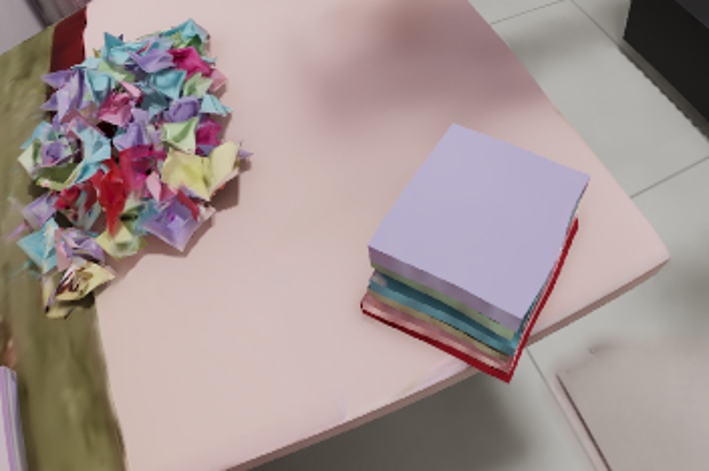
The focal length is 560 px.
[INFO] depth of the lilac square paper sheet at x=512, y=232: 43.3 centimeters.
[INFO] estimated width of the lilac square paper sheet at x=512, y=232: 13.2 centimeters.
